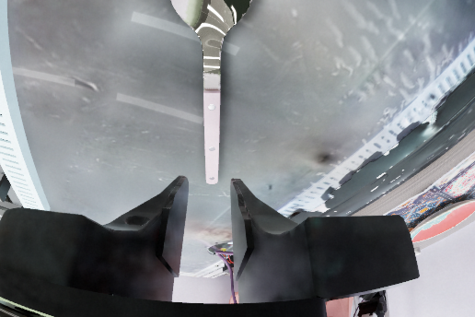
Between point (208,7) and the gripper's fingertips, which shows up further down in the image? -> the gripper's fingertips
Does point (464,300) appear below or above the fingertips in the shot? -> below
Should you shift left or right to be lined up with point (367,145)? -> right
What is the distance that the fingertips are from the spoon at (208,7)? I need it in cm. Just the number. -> 9.6
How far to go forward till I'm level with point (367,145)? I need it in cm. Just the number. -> 6.2
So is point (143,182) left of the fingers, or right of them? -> left
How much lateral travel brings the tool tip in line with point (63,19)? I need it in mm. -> left by 93
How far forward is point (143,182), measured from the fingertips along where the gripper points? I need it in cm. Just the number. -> 5.9
